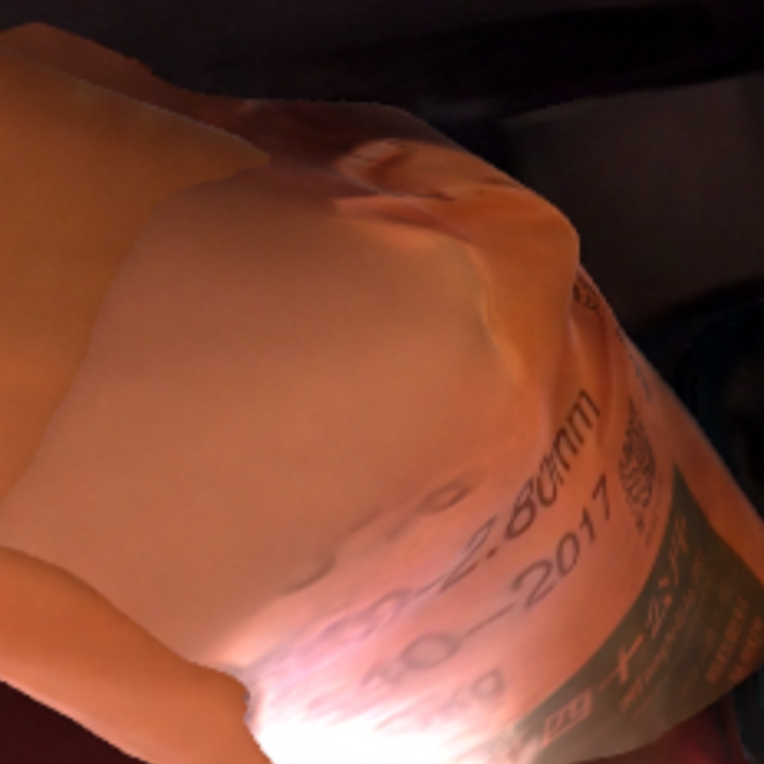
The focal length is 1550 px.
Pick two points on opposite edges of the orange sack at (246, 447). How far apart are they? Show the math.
Physical size ≈ 38.6 cm
Endpoints: (99, 737), (415, 118)
Size in the image = √((415 - 99)² + (737 - 118)²) = 695 px
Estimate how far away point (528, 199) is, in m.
0.81
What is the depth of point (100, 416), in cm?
69.9
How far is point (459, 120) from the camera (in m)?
1.12
